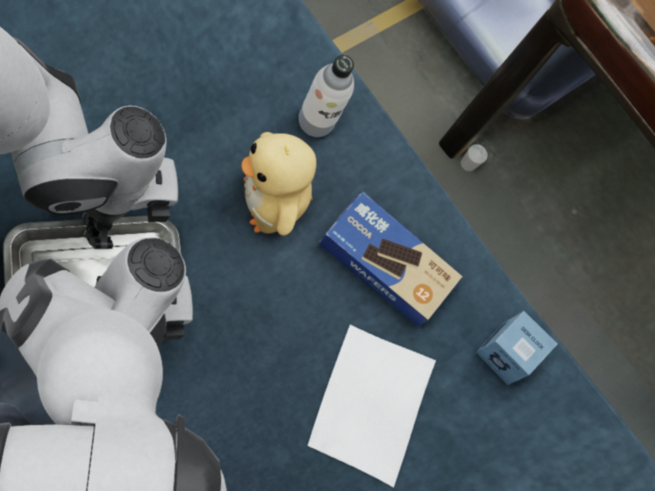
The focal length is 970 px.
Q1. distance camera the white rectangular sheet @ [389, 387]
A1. Approx. 150 cm.

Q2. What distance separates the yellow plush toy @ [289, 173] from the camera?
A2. Approx. 137 cm.

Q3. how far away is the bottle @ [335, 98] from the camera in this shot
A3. Approx. 147 cm.

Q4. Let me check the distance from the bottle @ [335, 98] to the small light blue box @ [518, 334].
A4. Approx. 46 cm.

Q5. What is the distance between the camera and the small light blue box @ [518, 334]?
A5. Approx. 149 cm.

